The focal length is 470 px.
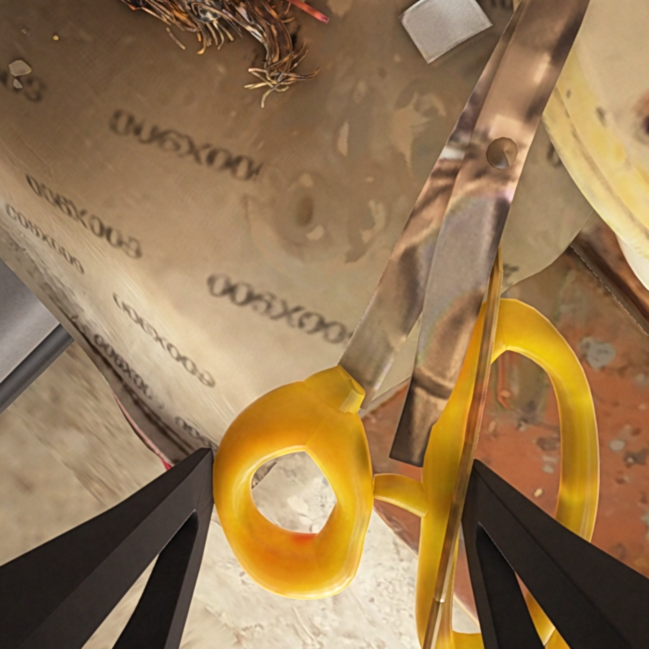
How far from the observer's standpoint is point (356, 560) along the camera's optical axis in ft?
0.378

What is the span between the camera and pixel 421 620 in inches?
4.58

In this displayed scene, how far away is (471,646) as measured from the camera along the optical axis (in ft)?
0.396

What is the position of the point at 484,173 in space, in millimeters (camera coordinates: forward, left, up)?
(100, -34, 32)

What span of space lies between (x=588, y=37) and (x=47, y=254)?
0.937 feet

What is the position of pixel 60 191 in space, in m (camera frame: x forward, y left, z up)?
(0.212, 0.119, 0.060)

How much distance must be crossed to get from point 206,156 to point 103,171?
0.046 meters

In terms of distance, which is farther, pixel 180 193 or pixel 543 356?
pixel 180 193

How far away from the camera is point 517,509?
0.084m

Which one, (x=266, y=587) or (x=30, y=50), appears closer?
(x=266, y=587)

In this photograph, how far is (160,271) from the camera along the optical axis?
0.206m

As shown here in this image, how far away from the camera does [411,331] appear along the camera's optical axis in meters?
0.204

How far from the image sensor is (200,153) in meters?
0.194

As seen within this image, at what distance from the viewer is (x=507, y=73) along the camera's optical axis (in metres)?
0.096

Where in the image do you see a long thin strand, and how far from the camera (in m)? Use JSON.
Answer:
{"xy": [458, 512], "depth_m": 0.103}

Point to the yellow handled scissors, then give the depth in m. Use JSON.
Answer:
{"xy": [446, 210], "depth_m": 0.102}

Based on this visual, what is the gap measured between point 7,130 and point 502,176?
213 mm

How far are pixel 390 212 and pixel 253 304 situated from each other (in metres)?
0.071
